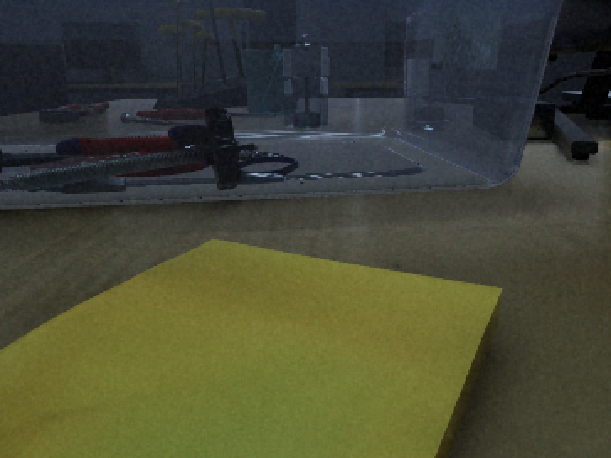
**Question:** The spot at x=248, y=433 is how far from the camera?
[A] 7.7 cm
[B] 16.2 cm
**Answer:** A

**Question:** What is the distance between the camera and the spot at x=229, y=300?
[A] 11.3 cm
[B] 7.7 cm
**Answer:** A

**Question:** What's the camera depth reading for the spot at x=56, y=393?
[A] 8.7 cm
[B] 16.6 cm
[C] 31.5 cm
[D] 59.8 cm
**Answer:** A

